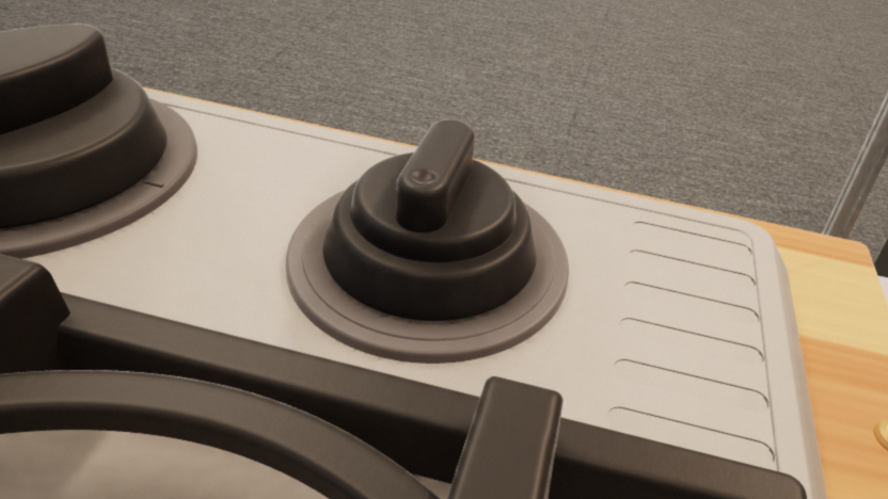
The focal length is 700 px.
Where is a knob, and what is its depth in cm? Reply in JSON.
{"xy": [475, 254], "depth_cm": 10.9}
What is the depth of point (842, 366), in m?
0.132
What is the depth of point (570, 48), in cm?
161.7
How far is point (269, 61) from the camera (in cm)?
136.7
